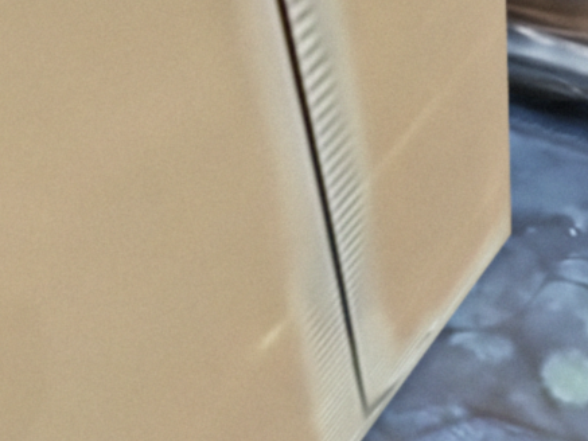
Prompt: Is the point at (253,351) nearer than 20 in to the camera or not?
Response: Yep.

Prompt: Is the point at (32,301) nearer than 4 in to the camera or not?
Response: Nope.

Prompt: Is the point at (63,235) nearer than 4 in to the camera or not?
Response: Nope.

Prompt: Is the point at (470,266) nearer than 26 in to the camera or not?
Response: Yep.

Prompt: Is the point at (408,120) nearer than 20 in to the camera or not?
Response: Yep.

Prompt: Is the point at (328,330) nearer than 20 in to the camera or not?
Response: Yep.

